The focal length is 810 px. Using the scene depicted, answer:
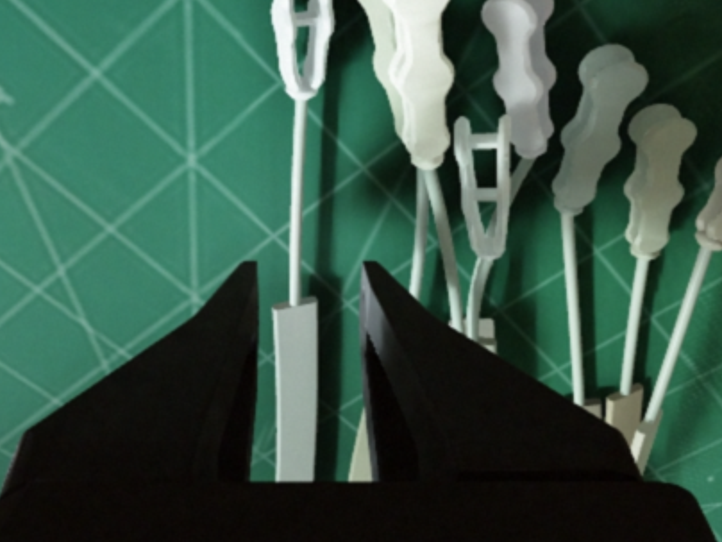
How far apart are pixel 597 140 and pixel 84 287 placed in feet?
0.37

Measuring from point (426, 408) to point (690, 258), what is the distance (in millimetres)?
113

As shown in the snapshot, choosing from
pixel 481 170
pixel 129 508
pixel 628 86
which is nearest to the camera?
pixel 129 508

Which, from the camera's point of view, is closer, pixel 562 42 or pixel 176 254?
pixel 562 42

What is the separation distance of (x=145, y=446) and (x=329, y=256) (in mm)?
101

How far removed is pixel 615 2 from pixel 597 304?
72 millimetres

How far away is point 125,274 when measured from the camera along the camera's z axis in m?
0.18

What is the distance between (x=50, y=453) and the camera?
8.1cm

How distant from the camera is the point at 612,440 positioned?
88 millimetres

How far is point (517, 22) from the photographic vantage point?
0.14m

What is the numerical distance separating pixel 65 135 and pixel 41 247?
29 mm

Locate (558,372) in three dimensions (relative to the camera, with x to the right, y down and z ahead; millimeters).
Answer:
(49, 25, 207)

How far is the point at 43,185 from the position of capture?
16.4 centimetres

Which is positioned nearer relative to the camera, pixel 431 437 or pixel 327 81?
pixel 431 437

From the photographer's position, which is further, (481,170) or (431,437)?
(481,170)

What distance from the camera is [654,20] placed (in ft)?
0.50

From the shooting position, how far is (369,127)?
0.532 feet

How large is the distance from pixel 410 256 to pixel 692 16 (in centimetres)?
7.2

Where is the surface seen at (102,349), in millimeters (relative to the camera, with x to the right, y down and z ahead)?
(-62, 19, 193)

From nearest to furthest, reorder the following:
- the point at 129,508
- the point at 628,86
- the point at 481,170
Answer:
the point at 129,508 < the point at 628,86 < the point at 481,170

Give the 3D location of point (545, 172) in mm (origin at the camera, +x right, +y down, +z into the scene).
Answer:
(38, -20, 171)

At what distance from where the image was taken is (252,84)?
155 mm

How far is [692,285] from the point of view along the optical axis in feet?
0.57
